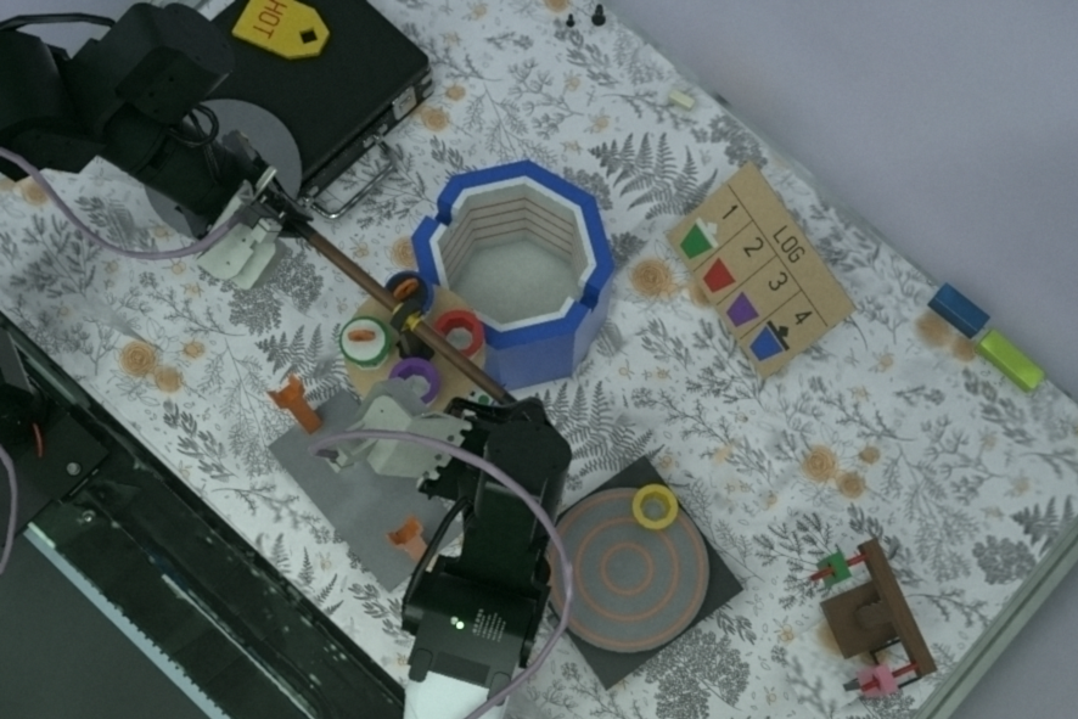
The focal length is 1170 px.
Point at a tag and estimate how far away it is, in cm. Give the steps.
Pixel: (288, 18)
Edges: (244, 9), (324, 44)
Apparent span = sqrt((324 - 244)^2 + (44 - 9)^2) = 87 px
Physical span: about 9.4 cm
Depth = focal length * physical span / apparent span = 1170 * 9.4 / 87 = 126.4 cm
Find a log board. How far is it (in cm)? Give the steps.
Pixel: (741, 277)
Edges: (707, 198), (811, 345)
Apparent span = sqrt((811 - 707)^2 + (345 - 198)^2) = 180 px
Physical span: about 19.7 cm
Depth = focal length * physical span / apparent span = 1170 * 19.7 / 180 = 128.1 cm
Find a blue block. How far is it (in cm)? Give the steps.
Pixel: (950, 299)
Edges: (936, 293), (981, 329)
Apparent span = sqrt((981 - 936)^2 + (329 - 293)^2) = 58 px
Physical span: about 6.3 cm
Depth = focal length * physical span / apparent span = 1170 * 6.3 / 58 = 127.1 cm
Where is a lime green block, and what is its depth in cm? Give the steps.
Pixel: (1012, 368)
Edges: (983, 337), (1036, 384)
Apparent span = sqrt((1036 - 983)^2 + (384 - 337)^2) = 71 px
Physical span: about 7.7 cm
Depth = focal length * physical span / apparent span = 1170 * 7.7 / 71 = 126.9 cm
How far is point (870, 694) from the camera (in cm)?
110.5
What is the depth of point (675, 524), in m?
1.202
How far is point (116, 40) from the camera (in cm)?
77.6
